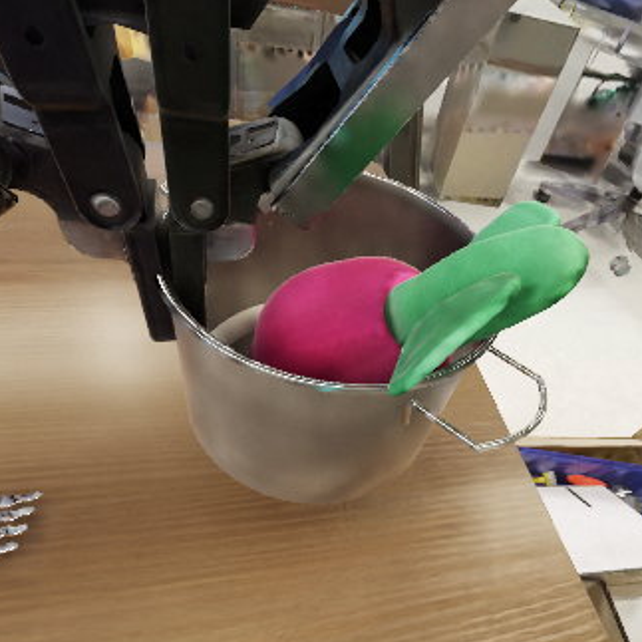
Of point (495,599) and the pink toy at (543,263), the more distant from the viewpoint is point (495,599).
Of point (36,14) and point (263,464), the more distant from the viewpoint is point (263,464).
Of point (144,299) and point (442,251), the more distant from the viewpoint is point (442,251).
